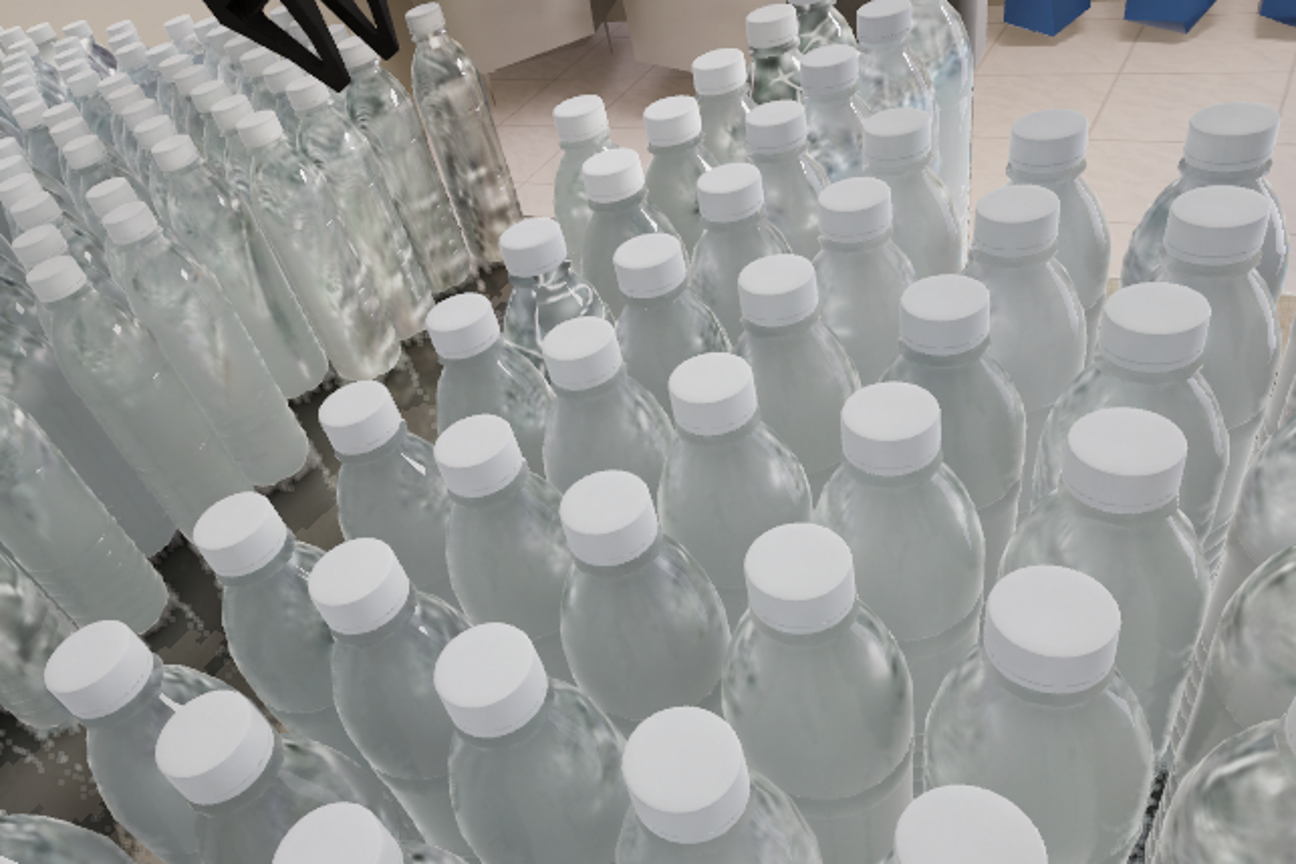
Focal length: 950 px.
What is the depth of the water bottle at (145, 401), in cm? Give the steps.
True size ≈ 5.7 cm
Edge pixels: (105, 432), (179, 376)
Size in pixels = √((179 − 105)² + (432 − 376)²) = 93 px
Distance = focal length × true size ÷ size in pixels = 950 × 5.7 ÷ 93 = 58.2 cm
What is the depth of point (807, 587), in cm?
24.4
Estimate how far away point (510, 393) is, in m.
0.400
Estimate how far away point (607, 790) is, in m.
0.271
